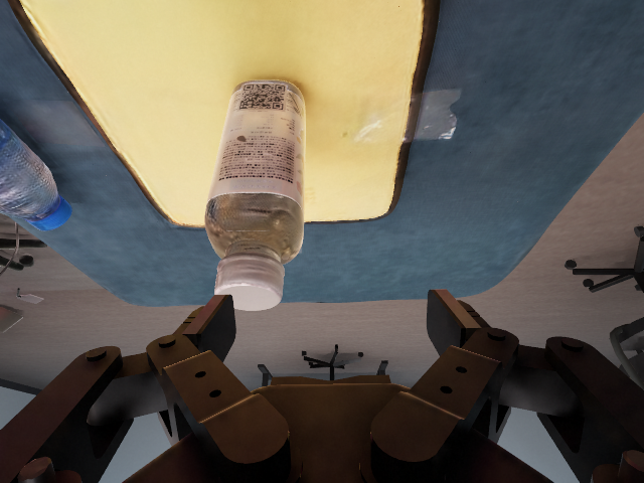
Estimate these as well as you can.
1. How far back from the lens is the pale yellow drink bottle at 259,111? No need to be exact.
0.24 m
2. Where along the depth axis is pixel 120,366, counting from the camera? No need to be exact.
0.10 m
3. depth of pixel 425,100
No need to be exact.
0.29 m
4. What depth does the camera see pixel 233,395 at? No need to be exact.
0.07 m
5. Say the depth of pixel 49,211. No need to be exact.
0.34 m
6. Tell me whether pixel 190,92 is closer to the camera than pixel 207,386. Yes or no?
no
